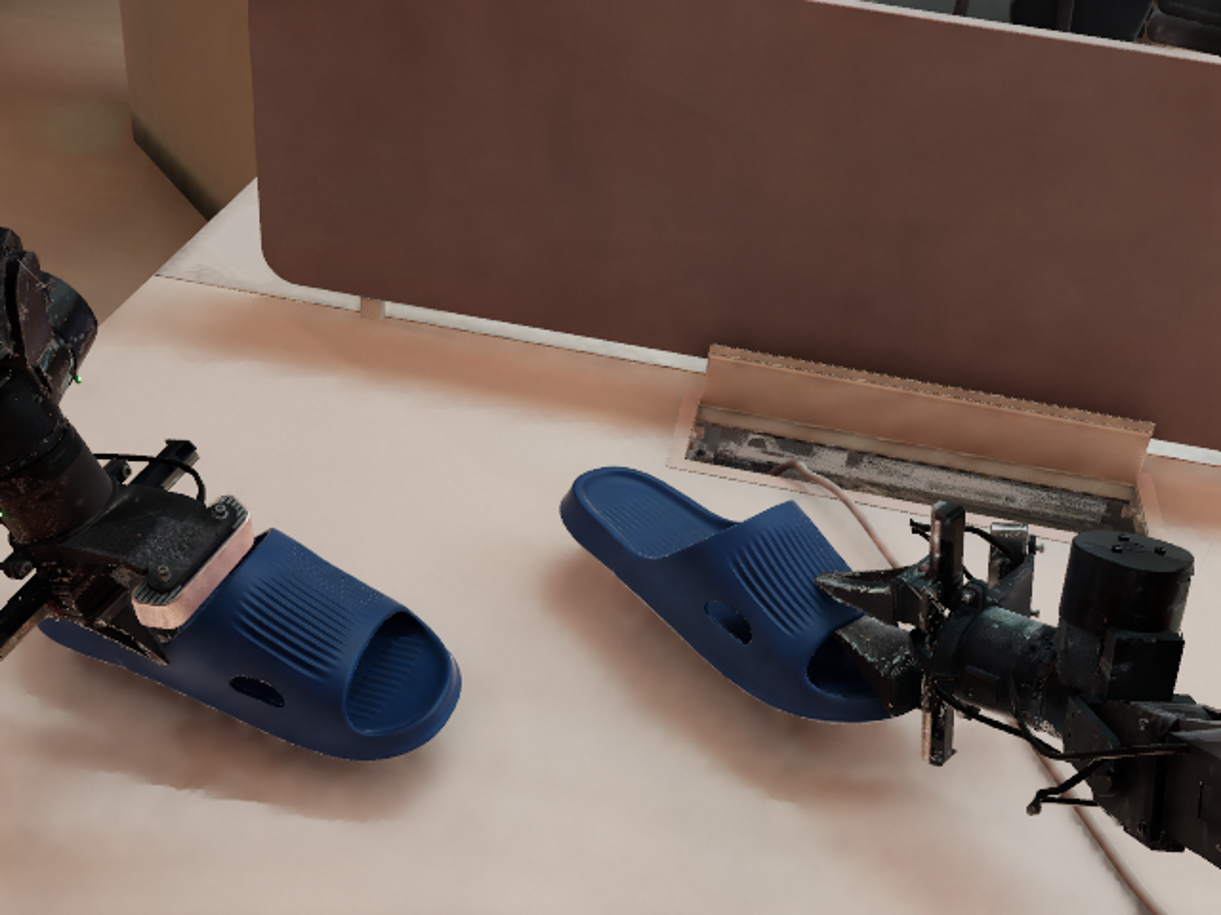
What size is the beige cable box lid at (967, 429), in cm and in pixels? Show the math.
True span ≈ 37.2 cm
Opposite edges: (704, 381), (1142, 462)
Span in pixels = sqrt((1142 - 704)^2 + (462 - 381)^2) = 445 px
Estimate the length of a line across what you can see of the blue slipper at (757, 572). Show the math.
True span ≈ 11.1 cm
Opposite edges: (690, 645), (808, 518)
Span in pixels = sqrt((808 - 690)^2 + (645 - 518)^2) = 173 px
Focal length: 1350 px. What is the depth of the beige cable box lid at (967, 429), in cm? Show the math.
Depth = focal length * true span / span in pixels = 1350 * 37.2 / 445 = 112.9 cm
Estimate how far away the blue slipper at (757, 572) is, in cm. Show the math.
Depth = focal length * true span / span in pixels = 1350 * 11.1 / 173 = 86.6 cm
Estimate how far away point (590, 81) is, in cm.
107.4
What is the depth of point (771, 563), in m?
0.835
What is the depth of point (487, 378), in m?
1.177
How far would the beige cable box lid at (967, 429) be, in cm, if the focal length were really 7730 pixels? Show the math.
Depth = focal length * true span / span in pixels = 7730 * 37.2 / 445 = 646.2 cm
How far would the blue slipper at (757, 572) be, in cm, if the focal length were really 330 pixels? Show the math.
Depth = focal length * true span / span in pixels = 330 * 11.1 / 173 = 21.2 cm
